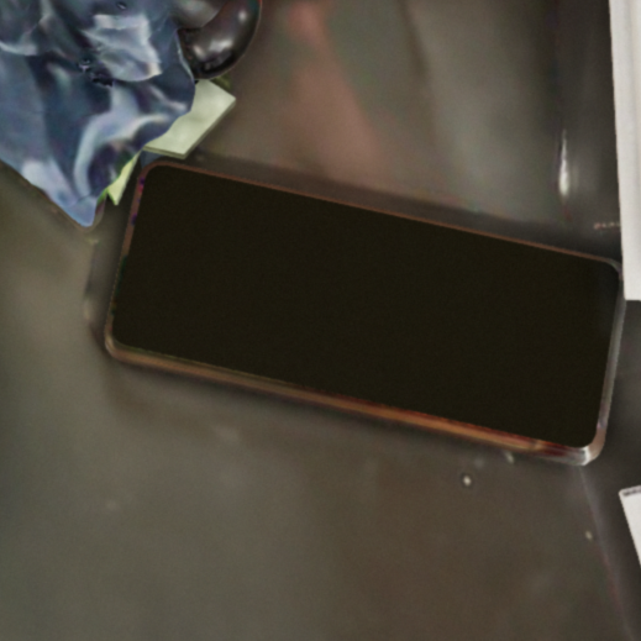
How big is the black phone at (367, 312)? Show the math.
Physical size ≈ 20.0 cm
Endpoints: (119, 257), (615, 367)
Size in pixels = √((615 − 119)² + (367 − 257)²) = 508 px
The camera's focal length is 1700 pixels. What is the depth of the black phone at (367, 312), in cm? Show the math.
Distance = focal length × physical size ÷ size in pixels = 1700 × 20.0 ÷ 508 = 66.9 cm
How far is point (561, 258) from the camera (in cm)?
68.0
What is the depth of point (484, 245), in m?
0.68
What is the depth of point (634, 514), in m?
0.62
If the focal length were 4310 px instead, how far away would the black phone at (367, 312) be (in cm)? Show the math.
Distance = focal length × physical size ÷ size in pixels = 4310 × 20.0 ÷ 508 = 169.7 cm
